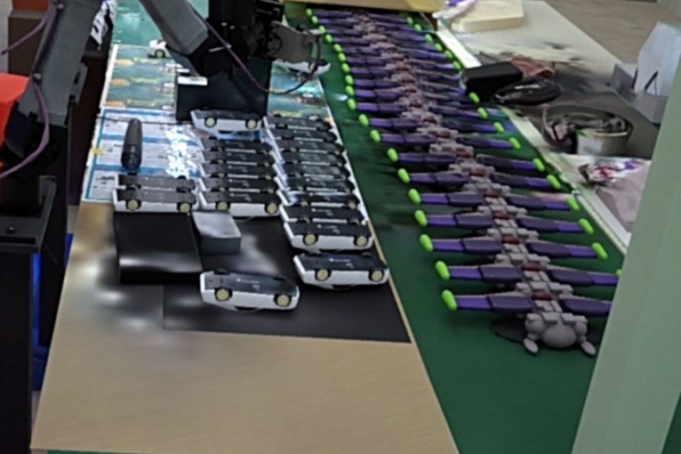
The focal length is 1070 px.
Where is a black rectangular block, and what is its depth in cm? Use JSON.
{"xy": [164, 261], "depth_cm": 146.7}
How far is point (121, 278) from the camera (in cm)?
143.6
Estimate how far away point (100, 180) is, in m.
1.750
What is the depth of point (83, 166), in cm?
330.0
